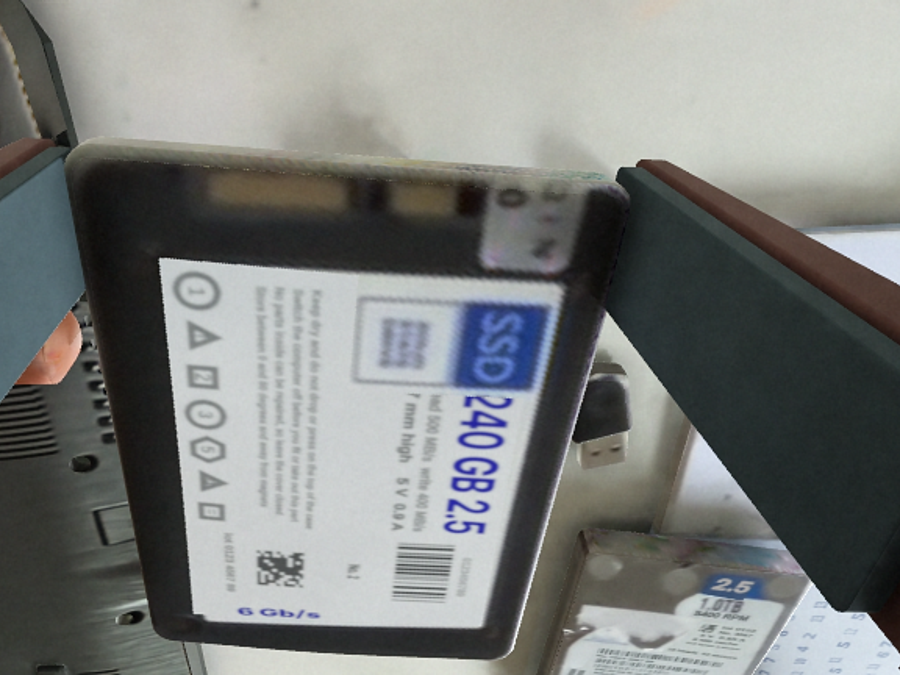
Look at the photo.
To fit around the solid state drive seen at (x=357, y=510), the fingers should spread eight centimetres.
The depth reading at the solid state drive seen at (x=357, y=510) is twelve centimetres.
